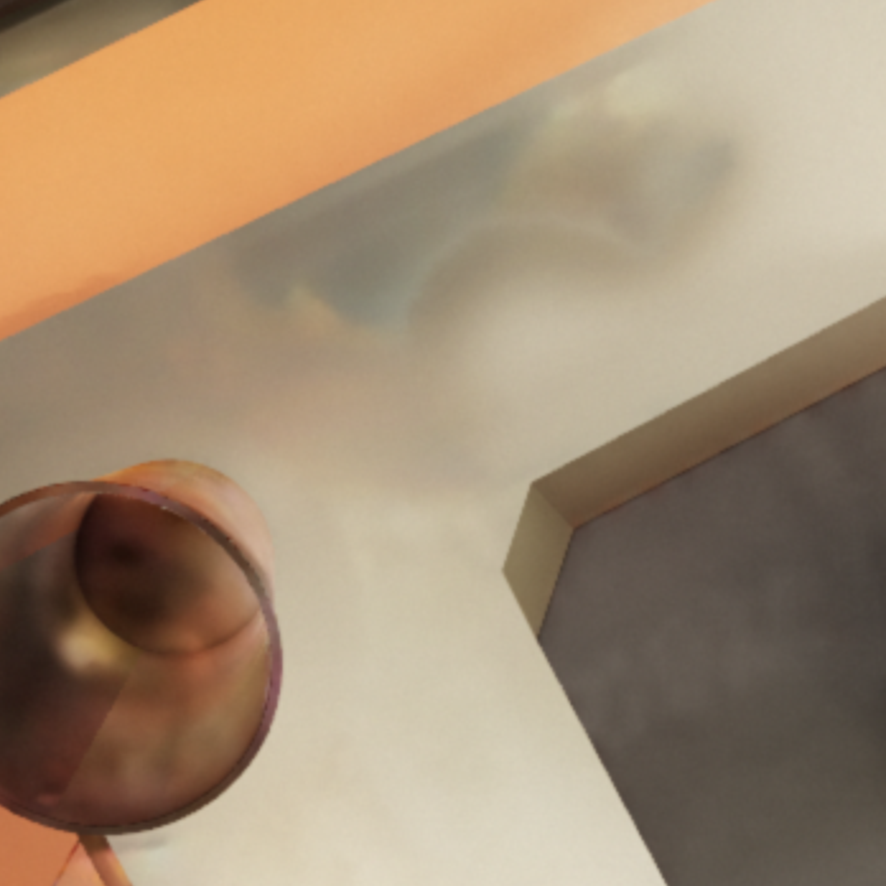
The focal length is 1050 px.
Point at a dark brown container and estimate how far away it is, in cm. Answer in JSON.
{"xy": [174, 673], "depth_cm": 97.0}
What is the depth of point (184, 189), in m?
0.603
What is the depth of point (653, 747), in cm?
78.1
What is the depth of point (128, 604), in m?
1.002
